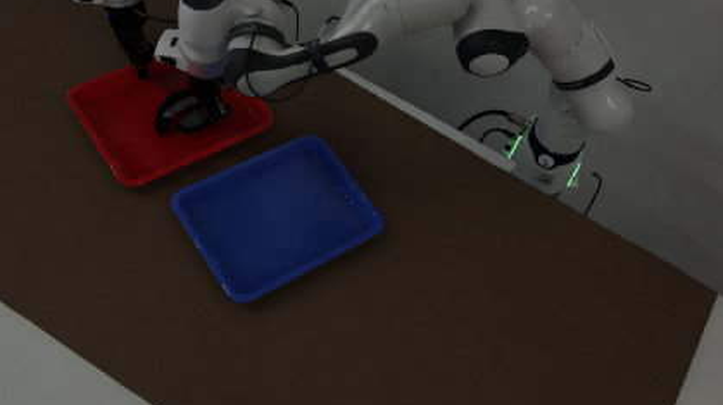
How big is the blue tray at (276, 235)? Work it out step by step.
Physical size ≈ 33.1 cm
Edges: (200, 254), (350, 175)
Apparent size = √((350 − 200)² + (254 − 175)²) = 170 px
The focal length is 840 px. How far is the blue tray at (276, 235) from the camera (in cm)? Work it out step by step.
Depth = focal length × physical size / apparent size = 840 × 33.1 / 170 = 163.6 cm
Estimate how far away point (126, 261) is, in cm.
148.4
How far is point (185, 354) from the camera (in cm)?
140.9
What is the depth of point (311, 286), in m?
1.528
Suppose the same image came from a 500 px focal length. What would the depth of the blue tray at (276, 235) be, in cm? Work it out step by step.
Depth = focal length × physical size / apparent size = 500 × 33.1 / 170 = 97.4 cm
